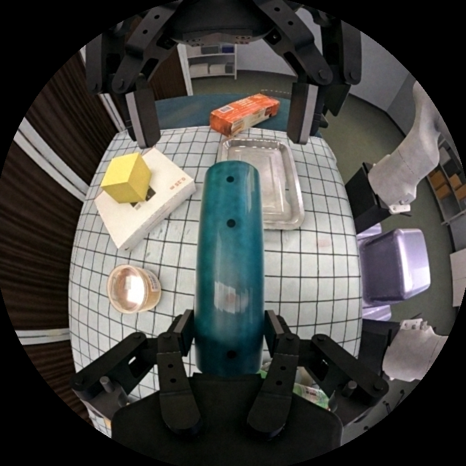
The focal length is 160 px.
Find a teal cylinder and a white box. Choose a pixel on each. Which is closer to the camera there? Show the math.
Teal cylinder: at (235, 275), depth ≈ 10.0 cm
White box: at (127, 228), depth ≈ 27.1 cm
Comparison: 10.0 < 27.1
Closer: teal cylinder
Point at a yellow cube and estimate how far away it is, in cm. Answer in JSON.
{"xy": [121, 177], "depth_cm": 22.6}
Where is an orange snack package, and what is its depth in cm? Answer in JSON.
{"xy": [250, 111], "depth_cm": 37.0}
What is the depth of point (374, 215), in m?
0.40
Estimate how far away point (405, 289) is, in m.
0.24
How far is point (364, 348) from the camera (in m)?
0.28
